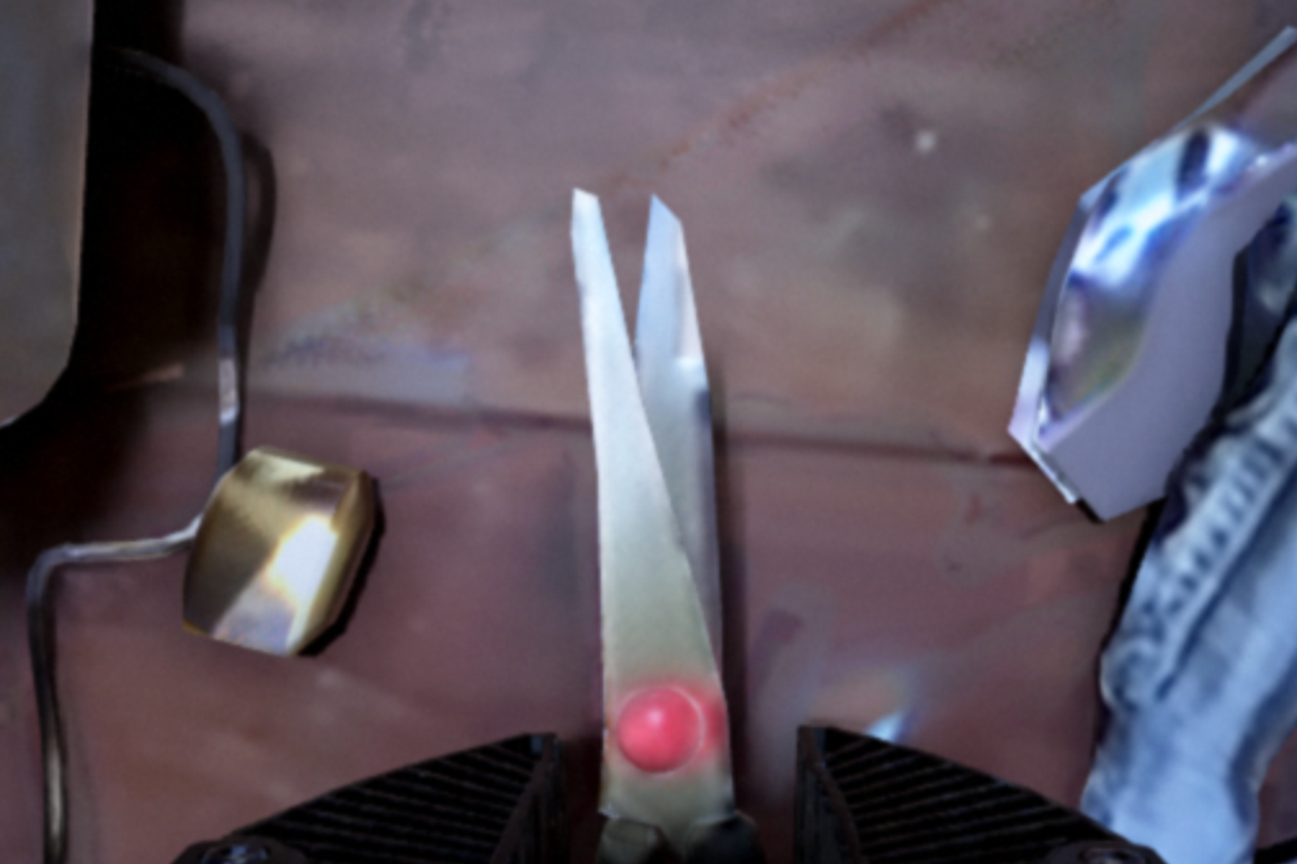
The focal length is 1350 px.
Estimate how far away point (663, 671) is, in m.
0.151
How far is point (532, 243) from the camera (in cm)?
22.7
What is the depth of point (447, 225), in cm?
22.7
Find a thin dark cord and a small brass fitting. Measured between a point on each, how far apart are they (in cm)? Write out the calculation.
Thin dark cord: pixel (50, 811), depth: about 22.4 cm
Small brass fitting: pixel (261, 527), depth: about 21.0 cm
Gap in the image plane: about 6.2 cm
Depth gap = 22.4 - 21.0 = 1.4 cm
Total distance = sqrt(gap in the image plane^2 + depth gap^2) = sqrt(6.2^2 + 1.4^2) = 6.4 cm
